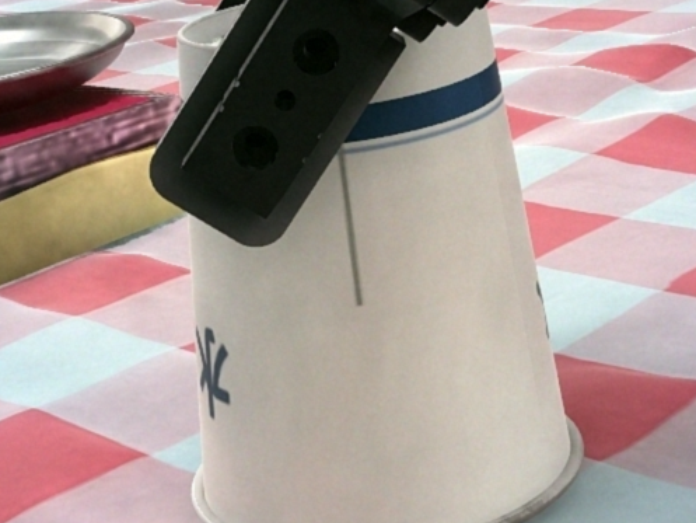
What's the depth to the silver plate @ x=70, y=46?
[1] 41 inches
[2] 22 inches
2
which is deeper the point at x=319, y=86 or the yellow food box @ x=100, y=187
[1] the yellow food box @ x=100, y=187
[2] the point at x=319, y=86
1
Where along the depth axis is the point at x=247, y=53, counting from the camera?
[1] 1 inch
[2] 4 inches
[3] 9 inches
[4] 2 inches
3
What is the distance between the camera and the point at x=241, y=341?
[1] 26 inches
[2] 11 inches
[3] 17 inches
2
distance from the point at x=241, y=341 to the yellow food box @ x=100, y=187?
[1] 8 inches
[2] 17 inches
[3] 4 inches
1
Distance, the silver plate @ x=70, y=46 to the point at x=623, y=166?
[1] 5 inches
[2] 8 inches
2
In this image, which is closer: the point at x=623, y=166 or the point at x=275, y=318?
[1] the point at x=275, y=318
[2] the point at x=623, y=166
1
